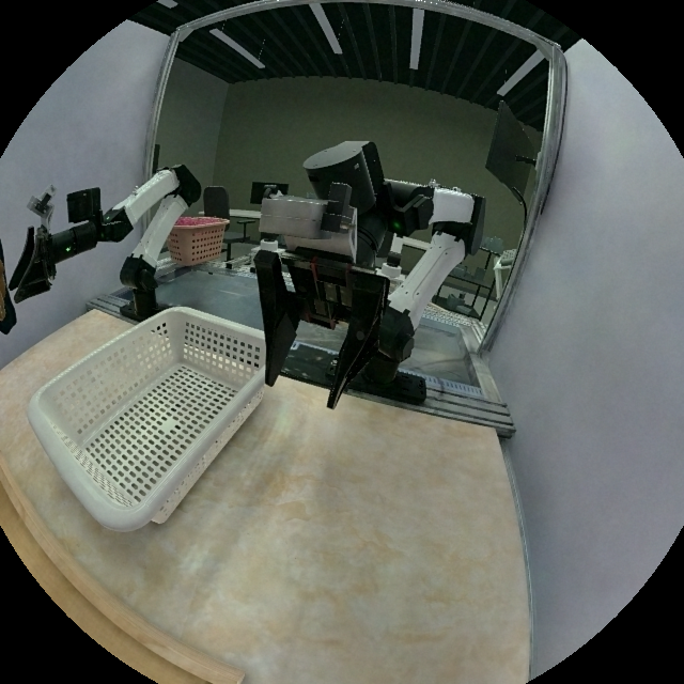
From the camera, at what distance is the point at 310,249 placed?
20.5cm

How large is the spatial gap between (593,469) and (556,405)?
0.501 feet

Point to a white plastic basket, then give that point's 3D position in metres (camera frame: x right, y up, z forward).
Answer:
(111, 519), at (-0.185, -0.143, 0.123)

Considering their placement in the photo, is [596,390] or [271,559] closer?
[271,559]

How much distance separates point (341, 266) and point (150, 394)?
0.41m

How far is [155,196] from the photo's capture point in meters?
0.46

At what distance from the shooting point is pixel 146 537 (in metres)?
0.19

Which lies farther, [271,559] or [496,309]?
[496,309]

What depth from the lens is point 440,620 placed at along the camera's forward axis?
0.16m

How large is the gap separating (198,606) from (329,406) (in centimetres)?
26.3

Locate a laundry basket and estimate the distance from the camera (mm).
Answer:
(181, 230), 850 mm

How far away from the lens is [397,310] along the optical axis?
0.43 metres

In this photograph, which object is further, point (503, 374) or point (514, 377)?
point (503, 374)

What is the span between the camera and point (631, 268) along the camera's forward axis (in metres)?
0.21

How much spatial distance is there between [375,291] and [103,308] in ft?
2.82

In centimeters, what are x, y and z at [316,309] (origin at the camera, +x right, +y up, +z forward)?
(-2.5, 3.3, 26.5)

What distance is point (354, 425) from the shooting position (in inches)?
16.54

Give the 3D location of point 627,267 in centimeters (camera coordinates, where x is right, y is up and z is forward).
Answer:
(42.2, 11.0, 21.9)

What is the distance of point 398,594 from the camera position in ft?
0.64
